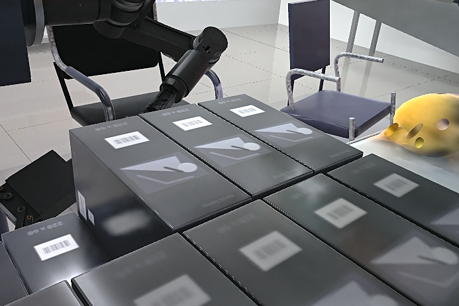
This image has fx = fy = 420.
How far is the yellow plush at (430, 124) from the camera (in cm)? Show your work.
Real span ≈ 12.2 cm
Edge pixels: (426, 156), (434, 93)
Apparent span = √((434 - 426)² + (156 - 93)²) = 64 px
Distance = focal length · real span / apparent span = 420 · 12.2 / 64 = 80.1 cm
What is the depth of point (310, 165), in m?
0.387
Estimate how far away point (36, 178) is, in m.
0.720
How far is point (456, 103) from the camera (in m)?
0.780
